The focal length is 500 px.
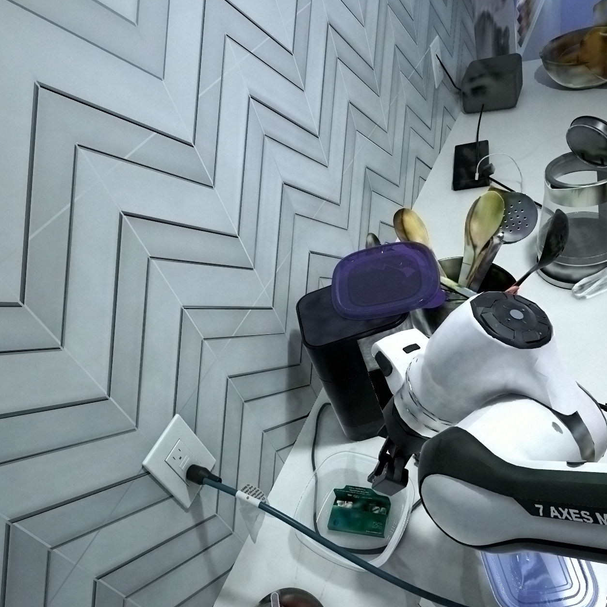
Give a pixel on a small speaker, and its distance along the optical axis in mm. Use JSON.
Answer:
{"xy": [484, 75], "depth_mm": 1571}

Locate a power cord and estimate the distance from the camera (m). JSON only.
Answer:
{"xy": [197, 473], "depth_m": 0.668}

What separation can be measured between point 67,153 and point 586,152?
33.42 inches

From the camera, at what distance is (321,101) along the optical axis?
3.016ft

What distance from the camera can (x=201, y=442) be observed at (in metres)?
0.706

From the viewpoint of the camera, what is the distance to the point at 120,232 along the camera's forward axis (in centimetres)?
56.5

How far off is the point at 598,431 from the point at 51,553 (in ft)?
1.796

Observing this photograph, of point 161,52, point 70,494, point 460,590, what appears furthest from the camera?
point 460,590

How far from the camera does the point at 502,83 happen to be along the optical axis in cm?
155.4

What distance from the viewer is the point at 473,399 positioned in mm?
462

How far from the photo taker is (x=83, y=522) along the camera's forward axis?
0.556 metres

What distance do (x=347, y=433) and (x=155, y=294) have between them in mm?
451

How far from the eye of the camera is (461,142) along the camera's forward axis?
61.25 inches

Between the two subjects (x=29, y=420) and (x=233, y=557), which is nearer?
(x=29, y=420)

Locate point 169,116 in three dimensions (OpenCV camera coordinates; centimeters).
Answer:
(-16.5, -22.9, 61.3)

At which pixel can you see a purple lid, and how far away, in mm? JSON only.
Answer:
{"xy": [392, 291], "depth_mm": 775}

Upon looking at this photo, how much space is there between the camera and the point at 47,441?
511 millimetres

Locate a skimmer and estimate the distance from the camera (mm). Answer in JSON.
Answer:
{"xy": [500, 238], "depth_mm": 874}

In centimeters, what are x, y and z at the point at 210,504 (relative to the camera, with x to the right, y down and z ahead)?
(-13.8, 29.9, 74.2)

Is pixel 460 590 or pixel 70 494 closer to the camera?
pixel 70 494

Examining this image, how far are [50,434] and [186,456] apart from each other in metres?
0.206
